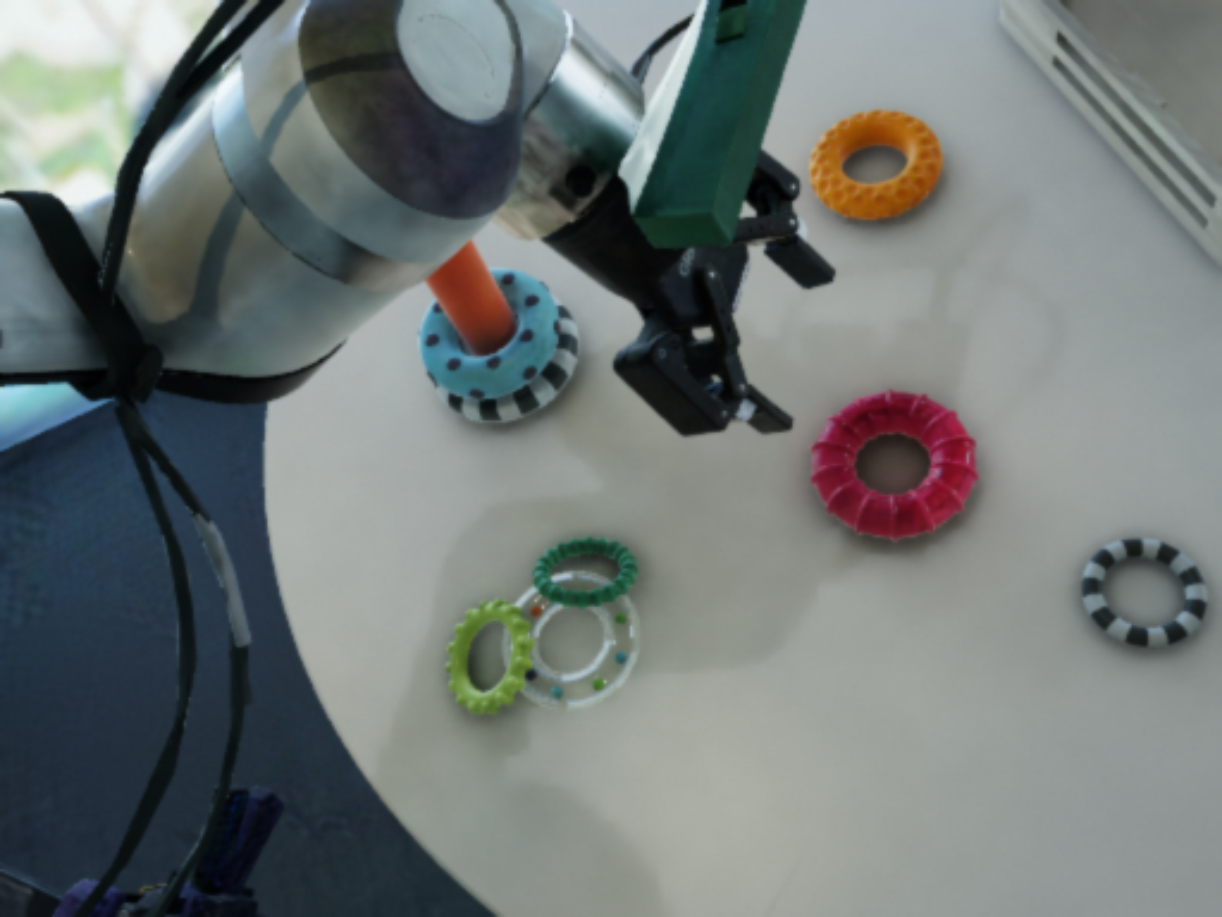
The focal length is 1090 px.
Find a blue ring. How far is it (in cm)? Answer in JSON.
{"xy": [468, 385], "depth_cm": 70.3}
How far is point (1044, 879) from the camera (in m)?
0.538
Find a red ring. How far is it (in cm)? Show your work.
Pixel: (924, 428)
Opposite edges: (811, 465), (976, 465)
Size in pixels = 976 - 811 = 165 px
Actual size: about 9.3 cm
Depth = focal length * actual size / size in pixels = 1090 * 9.3 / 165 = 61.4 cm
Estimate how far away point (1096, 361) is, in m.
0.658
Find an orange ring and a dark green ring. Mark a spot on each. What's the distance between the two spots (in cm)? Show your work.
Orange ring: at (848, 139), depth: about 75.7 cm
Dark green ring: at (571, 598), depth: about 63.0 cm
Offset in the image plane: about 35.5 cm
Depth offset = 75.7 - 63.0 = 12.7 cm
Distance = sqrt(offset in the image plane^2 + depth offset^2) = sqrt(35.5^2 + 12.7^2) = 37.7 cm
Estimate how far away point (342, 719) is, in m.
0.670
